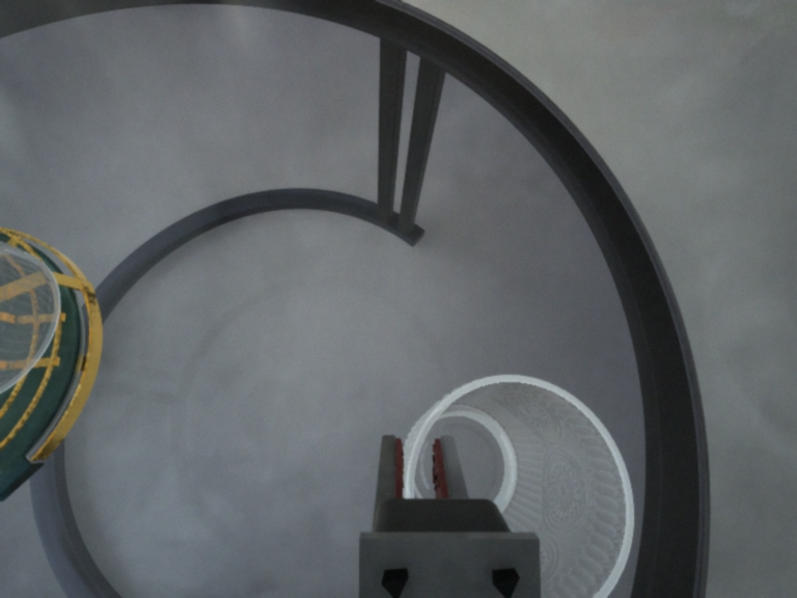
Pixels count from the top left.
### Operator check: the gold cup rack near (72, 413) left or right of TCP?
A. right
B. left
B

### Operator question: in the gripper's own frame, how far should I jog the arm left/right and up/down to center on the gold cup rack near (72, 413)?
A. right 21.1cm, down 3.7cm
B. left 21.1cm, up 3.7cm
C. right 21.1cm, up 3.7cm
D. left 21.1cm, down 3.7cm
D

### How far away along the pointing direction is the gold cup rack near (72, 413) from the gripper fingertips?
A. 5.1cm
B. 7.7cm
B

